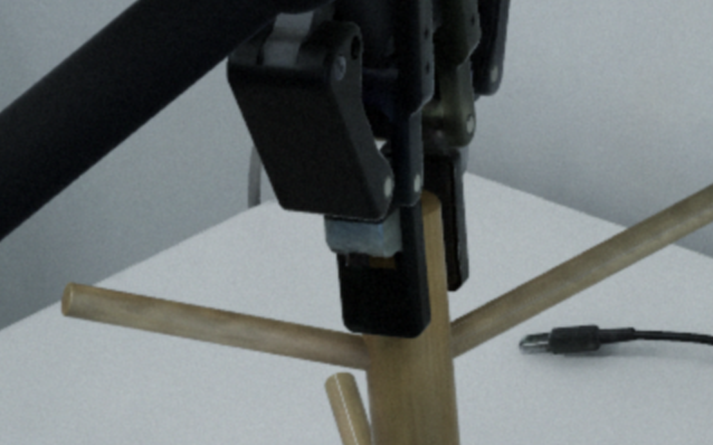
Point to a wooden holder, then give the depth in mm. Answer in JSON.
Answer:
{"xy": [404, 378], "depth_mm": 1272}

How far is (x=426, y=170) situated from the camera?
1.270 metres

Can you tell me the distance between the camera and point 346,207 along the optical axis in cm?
121.7

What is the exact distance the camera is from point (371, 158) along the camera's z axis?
1.209 meters

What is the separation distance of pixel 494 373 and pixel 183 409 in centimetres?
12.5

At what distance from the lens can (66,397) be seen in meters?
2.005

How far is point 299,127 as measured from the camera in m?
1.195

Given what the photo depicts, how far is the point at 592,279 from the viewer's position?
1.278 meters

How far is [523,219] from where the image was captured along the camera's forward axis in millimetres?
2116

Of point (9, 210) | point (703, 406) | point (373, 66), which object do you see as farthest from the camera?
point (703, 406)

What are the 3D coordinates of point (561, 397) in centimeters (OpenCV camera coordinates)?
(8.1, 6.9, 196.7)

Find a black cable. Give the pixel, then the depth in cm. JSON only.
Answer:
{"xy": [574, 333], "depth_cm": 199.2}

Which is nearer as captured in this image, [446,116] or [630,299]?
[446,116]

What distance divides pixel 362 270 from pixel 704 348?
0.753 m

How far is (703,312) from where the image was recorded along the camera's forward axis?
6.638ft

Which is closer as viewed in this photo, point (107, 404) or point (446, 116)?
point (446, 116)

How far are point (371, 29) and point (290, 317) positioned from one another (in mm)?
845

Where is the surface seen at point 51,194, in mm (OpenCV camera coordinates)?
(-57, -5, 934)

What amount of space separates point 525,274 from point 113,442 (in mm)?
205
